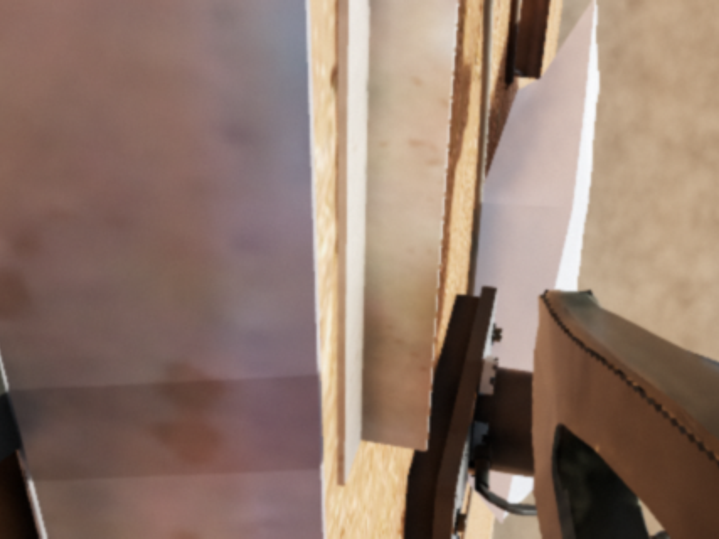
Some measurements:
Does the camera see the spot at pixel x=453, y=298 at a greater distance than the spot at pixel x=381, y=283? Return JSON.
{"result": true}

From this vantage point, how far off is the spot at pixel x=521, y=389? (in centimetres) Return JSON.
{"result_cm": 52.0}

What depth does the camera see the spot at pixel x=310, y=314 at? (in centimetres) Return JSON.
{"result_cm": 6.3}

